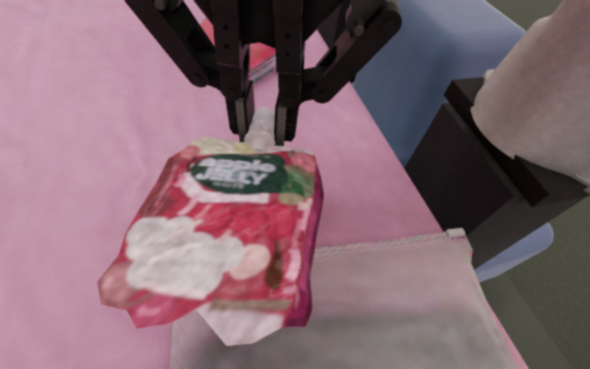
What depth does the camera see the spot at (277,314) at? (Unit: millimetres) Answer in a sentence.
The depth is 134 millimeters.
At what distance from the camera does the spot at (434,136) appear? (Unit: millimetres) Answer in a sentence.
The camera is 408 millimeters from the spot at (434,136).
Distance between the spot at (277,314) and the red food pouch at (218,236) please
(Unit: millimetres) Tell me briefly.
About 43 millimeters, straight-line.
